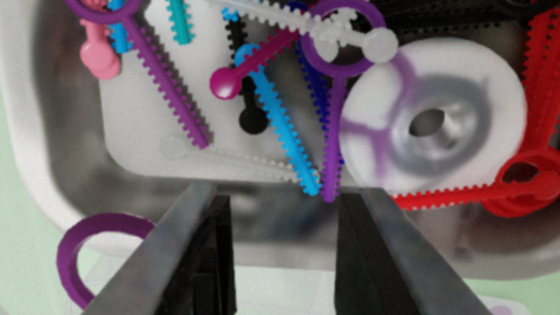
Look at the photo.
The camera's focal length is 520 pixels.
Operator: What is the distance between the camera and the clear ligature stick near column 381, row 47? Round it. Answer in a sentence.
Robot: The depth of the clear ligature stick near column 381, row 47 is 16 cm.
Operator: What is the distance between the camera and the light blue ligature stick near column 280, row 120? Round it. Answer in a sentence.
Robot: The depth of the light blue ligature stick near column 280, row 120 is 19 cm.
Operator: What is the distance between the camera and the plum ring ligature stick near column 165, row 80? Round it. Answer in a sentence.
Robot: The depth of the plum ring ligature stick near column 165, row 80 is 18 cm.
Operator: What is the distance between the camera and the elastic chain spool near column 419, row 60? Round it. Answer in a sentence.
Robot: The depth of the elastic chain spool near column 419, row 60 is 17 cm.
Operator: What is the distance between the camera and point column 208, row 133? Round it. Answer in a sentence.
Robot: The depth of point column 208, row 133 is 19 cm.
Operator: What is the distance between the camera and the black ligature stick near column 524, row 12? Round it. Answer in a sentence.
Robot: The depth of the black ligature stick near column 524, row 12 is 17 cm.
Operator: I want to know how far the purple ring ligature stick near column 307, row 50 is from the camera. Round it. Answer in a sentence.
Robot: From the viewpoint of this photo, the purple ring ligature stick near column 307, row 50 is 17 cm away.
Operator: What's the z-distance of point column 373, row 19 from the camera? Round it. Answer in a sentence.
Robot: The z-distance from the camera to point column 373, row 19 is 16 cm.
